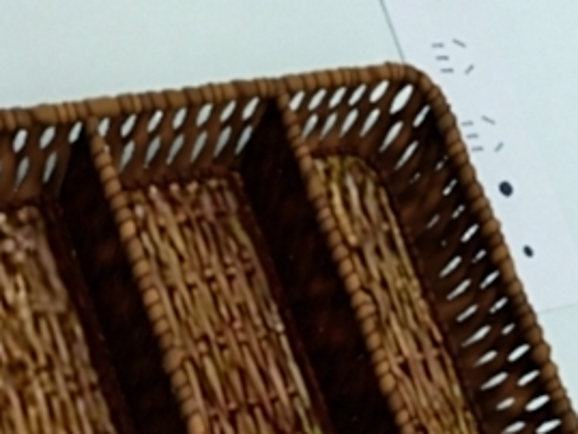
How far is the surface at x=415, y=166 to the surface at x=269, y=430 in meters?
Answer:
0.132 meters.
I'd like the distance from the camera to the surface at x=415, y=166. (Unit: meters)
Answer:
0.521 meters.
If I'm looking through this camera, how far away is the surface at x=525, y=323 in meters?
Answer:
0.483 meters.
distance from camera to the surface at x=177, y=93 in meters?
Answer:
0.440 meters.
